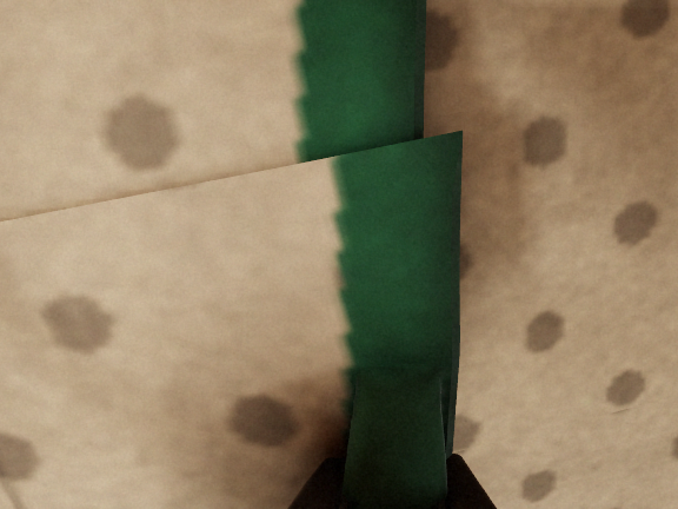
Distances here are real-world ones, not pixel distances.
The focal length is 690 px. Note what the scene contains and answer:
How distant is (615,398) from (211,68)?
103mm

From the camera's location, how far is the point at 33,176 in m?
0.084

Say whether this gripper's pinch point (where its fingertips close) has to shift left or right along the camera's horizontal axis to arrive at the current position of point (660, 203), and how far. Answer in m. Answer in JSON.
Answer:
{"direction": "right", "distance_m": 0.050}

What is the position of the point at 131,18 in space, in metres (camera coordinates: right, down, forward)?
(-0.023, -0.026, 0.078)

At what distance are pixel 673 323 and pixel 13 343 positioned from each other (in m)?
0.115

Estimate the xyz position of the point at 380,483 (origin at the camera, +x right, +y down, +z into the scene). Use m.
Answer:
(0.005, 0.026, 0.077)

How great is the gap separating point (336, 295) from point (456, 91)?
0.041 metres

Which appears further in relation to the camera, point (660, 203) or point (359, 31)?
point (660, 203)

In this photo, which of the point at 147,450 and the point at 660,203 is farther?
the point at 660,203

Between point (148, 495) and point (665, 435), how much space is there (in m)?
0.106

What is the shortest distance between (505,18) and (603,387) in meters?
0.075

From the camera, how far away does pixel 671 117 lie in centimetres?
11.5

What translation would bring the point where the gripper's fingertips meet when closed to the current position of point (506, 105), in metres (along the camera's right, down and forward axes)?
(0.019, -0.057, 0.011)

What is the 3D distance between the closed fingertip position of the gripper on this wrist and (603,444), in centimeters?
6.4

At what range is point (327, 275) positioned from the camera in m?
0.082

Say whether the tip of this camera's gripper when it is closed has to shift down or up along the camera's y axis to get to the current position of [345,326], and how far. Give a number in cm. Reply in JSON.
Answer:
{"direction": "up", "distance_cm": 2.5}

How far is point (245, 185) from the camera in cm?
8.0

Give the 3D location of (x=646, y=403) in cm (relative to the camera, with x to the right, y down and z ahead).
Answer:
(6.3, 3.1, 13.9)

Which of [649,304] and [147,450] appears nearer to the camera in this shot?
[147,450]

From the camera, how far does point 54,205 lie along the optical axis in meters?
0.084

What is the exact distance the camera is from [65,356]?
0.090 meters

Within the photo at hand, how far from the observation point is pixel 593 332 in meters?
0.129

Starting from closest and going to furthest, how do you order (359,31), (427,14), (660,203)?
(359,31) < (427,14) < (660,203)

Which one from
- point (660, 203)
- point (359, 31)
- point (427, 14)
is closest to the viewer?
point (359, 31)

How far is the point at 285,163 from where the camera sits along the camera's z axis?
0.081 m

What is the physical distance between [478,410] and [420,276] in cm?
5.8

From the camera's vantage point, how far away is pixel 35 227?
3.31 inches
